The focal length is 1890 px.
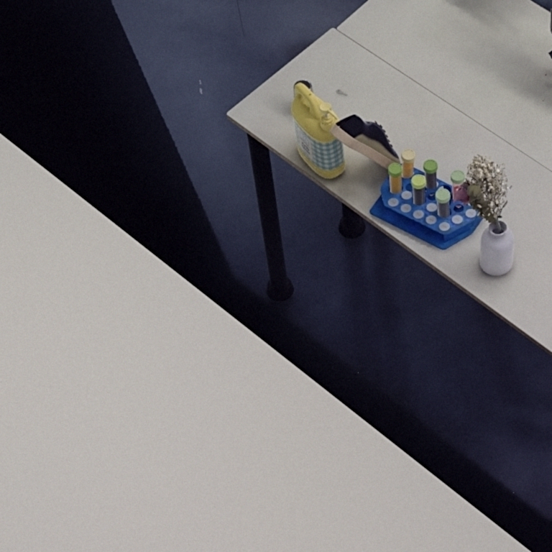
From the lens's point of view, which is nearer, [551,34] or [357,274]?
[551,34]

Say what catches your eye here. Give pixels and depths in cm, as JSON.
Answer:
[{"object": "yellow detergent bottle", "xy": [321, 149], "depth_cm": 449.6}, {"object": "white vase", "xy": [502, 251], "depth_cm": 429.7}]

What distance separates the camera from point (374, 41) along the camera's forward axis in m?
4.845

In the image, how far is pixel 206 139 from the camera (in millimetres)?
5687

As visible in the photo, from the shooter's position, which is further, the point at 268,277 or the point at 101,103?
the point at 101,103

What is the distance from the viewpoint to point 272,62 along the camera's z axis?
5849mm

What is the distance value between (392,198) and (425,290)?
33.63 inches

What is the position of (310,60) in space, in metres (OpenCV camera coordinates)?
(0.087, -0.550, 4.825)

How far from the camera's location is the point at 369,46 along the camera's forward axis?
4.836 meters

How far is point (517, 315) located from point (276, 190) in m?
1.400

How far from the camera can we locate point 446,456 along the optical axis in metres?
4.971

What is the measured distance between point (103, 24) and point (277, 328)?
1326mm

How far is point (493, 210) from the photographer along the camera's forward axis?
4.231 meters

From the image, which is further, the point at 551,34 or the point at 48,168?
the point at 48,168

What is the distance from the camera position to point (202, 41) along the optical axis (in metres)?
5.927

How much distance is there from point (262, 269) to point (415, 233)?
994mm

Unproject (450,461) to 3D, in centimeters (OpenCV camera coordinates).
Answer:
(45.8, 48.7, 496.1)

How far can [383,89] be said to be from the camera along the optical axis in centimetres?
474.6
